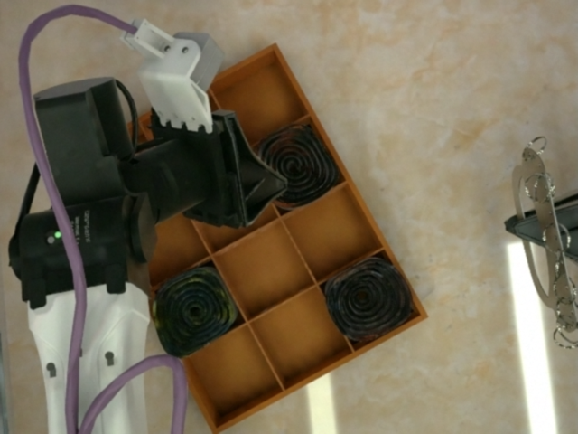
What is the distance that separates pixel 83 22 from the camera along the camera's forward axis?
803 mm

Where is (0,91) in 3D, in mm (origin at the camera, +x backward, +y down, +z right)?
(-800, -149, -344)

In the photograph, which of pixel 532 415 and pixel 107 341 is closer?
pixel 107 341

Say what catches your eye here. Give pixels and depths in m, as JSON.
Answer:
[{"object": "grey metal plate", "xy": [554, 256], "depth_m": 0.525}, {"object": "dark coil", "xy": [302, 146], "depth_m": 0.720}]

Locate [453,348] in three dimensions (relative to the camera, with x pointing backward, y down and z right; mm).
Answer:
(-774, 152, 190)

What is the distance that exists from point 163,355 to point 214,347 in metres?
0.441

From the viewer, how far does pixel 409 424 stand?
0.771 meters

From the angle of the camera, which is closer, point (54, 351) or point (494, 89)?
point (54, 351)

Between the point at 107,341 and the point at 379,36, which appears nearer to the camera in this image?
the point at 107,341

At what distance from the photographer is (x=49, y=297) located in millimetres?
404

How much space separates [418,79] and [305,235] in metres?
0.228

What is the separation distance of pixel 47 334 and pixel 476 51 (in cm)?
59.9

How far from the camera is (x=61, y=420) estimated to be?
1.256 ft

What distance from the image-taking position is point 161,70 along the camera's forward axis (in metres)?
0.516

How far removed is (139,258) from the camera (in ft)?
1.414

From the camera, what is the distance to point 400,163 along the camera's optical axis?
787mm

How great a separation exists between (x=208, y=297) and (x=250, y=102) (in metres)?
0.235

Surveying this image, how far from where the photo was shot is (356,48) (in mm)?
795
